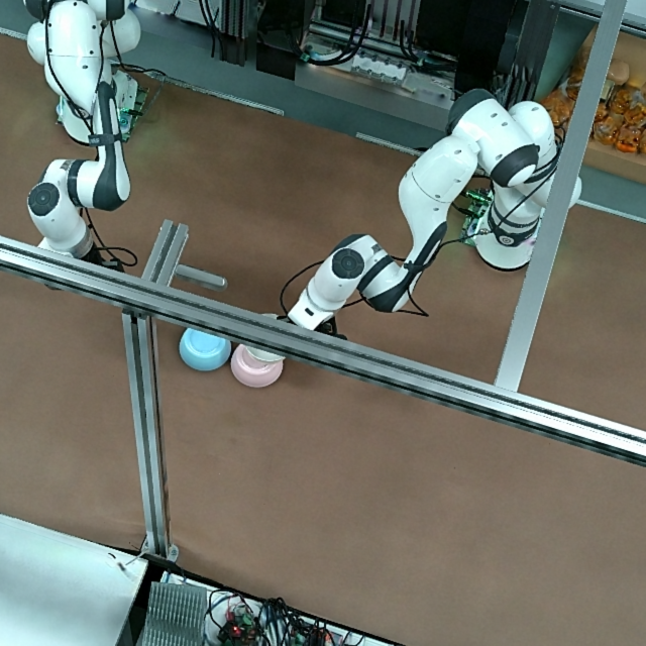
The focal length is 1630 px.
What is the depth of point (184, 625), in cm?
335.2
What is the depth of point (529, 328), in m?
2.515
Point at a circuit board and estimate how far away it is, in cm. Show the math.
Position in the image: (243, 638)
Edge pixels: (224, 625), (252, 625)
Size in the image = 252 - 224 = 28 px
Physical size ≈ 6.0 cm
Depth = focal length * physical size / size in the image = 1630 * 6.0 / 28 = 349.3 cm
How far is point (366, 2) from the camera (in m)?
4.816
